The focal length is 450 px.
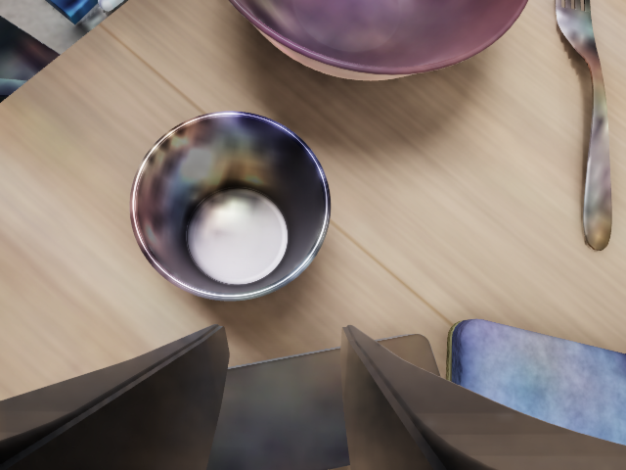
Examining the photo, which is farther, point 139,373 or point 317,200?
point 317,200

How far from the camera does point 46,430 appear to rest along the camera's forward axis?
40 mm

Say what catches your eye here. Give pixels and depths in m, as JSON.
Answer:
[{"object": "shiny metal cup", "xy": [203, 216], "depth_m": 0.217}, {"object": "metal utensil", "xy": [582, 34], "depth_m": 0.270}]

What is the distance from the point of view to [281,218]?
0.727 ft

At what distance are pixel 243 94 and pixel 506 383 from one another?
0.192 metres

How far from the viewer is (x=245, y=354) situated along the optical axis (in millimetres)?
207

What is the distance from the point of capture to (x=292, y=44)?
179 mm

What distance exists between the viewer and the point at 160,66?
0.236 metres

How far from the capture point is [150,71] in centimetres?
23.4

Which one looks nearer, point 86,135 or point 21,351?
point 21,351

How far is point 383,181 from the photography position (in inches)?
9.31

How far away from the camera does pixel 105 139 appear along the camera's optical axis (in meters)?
0.223

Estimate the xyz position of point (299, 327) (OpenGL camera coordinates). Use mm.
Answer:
(-6, -44, -213)

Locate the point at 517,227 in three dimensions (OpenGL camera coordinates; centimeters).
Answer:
(11.0, 0.4, -24.0)

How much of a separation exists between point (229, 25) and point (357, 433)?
232mm

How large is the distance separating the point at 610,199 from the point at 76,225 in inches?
10.94

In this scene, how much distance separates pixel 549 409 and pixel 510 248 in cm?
8.0

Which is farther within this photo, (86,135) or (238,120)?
(86,135)
